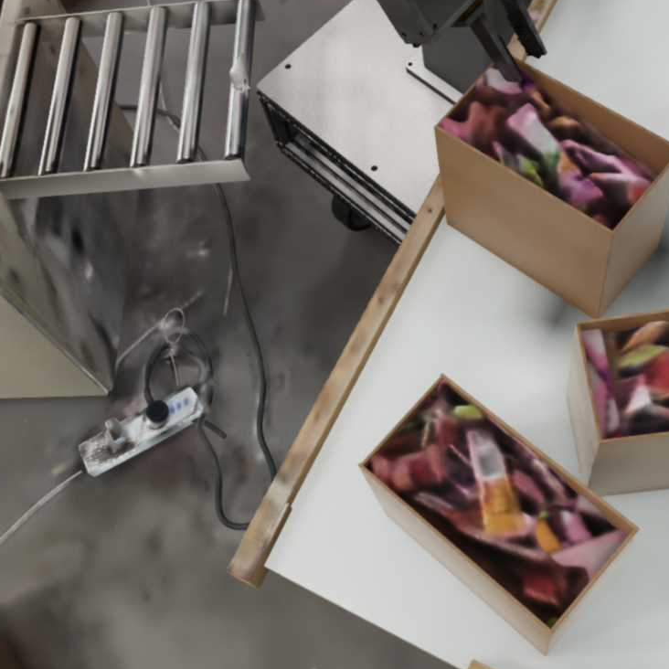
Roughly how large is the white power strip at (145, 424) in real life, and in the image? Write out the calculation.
Real span: about 23.6 cm
Opposite edges: (82, 458), (197, 397)
Span in the image = sqrt((197 - 82)^2 + (458 - 397)^2) = 130 px
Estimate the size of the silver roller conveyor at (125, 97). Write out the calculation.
Real span: about 35.9 cm
Opposite edges: (8, 107), (250, 87)
Span in the image = sqrt((250 - 8)^2 + (107 - 87)^2) = 243 px
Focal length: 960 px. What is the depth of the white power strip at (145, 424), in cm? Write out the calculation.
Distance from the camera = focal length * real span / span in the image = 960 * 23.6 / 130 = 174.3 cm
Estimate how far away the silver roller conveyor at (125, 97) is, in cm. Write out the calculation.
Distance from the camera = focal length * real span / span in the image = 960 * 35.9 / 243 = 141.8 cm
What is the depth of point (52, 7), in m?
1.541
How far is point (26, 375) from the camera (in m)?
1.654
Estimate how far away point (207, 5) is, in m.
1.389
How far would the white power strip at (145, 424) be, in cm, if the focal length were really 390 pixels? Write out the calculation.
Distance from the camera = focal length * real span / span in the image = 390 * 23.6 / 130 = 70.8 cm
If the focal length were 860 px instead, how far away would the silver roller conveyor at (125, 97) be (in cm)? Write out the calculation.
Distance from the camera = focal length * real span / span in the image = 860 * 35.9 / 243 = 127.1 cm
